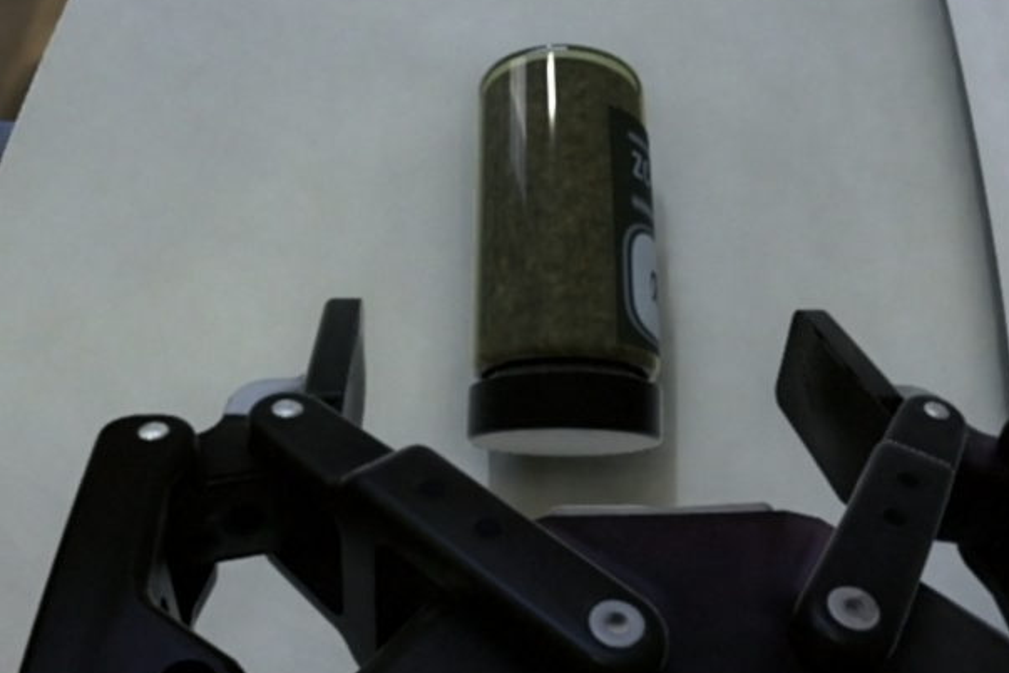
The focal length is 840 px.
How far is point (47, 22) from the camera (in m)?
1.093
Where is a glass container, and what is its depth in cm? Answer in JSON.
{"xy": [544, 283], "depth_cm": 17.4}
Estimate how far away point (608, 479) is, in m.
0.207
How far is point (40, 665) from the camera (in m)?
0.072
